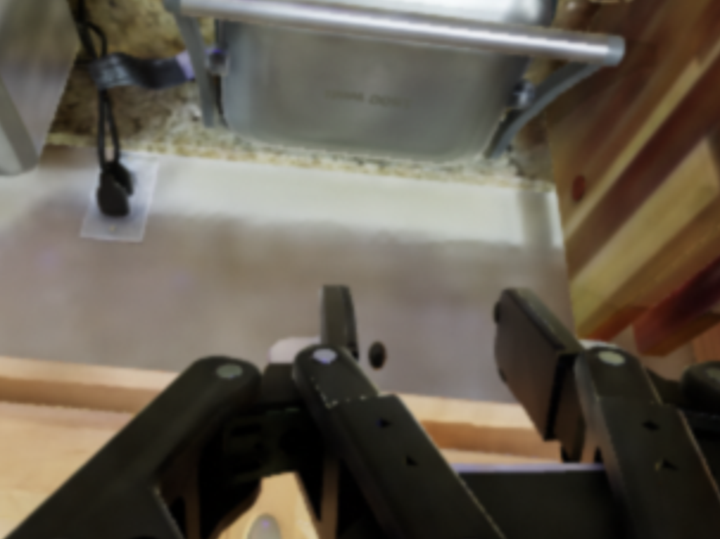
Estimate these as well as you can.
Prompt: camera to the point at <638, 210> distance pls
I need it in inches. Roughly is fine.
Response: approx. 22 in

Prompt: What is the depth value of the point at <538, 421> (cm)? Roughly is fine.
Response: approx. 15 cm

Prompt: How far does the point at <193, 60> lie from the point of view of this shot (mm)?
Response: approx. 568 mm

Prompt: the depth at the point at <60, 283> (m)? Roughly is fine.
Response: approx. 0.66 m

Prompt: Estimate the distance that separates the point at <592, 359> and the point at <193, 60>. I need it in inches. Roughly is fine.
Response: approx. 20 in

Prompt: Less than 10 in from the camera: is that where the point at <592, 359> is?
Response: yes

